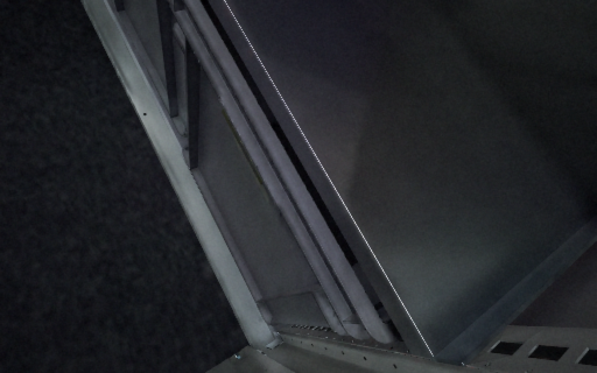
Question: Estimate depth: the spot at pixel (8, 54).
Answer: Approx. 75 centimetres.

Question: Looking at this photo, is the spot at pixel (412, 129) or the spot at pixel (141, 340) farther from where the picture was taken?
Answer: The spot at pixel (141, 340).

Question: quick check: the spot at pixel (496, 363) or the spot at pixel (70, 12) closer to cam?
Answer: The spot at pixel (496, 363).

Question: Of the spot at pixel (435, 100) and the spot at pixel (133, 136), which has the smaller depth?
Answer: The spot at pixel (435, 100).

Question: Let me check the distance from the spot at pixel (496, 363) to the spot at pixel (435, 100).
Answer: Approx. 20 centimetres.

Question: What's the 3D distance the spot at pixel (412, 129) to the spot at pixel (141, 340)?
Answer: Approx. 63 centimetres.

